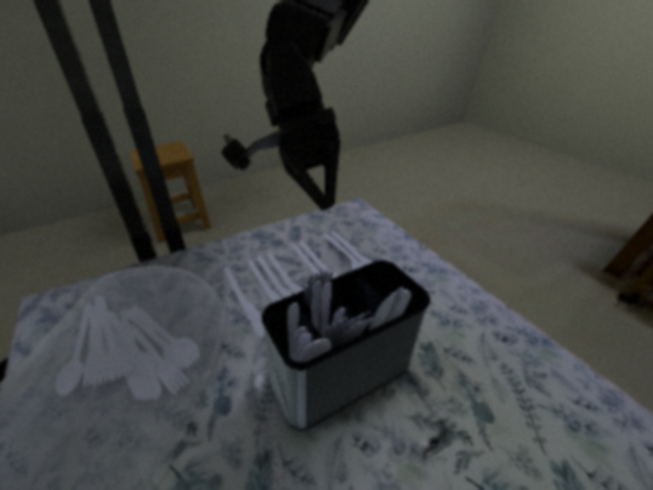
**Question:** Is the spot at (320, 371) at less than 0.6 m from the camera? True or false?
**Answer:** true

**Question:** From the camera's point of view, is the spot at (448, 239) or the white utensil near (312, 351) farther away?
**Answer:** spot at (448, 239)

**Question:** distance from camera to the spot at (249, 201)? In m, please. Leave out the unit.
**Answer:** 2.23

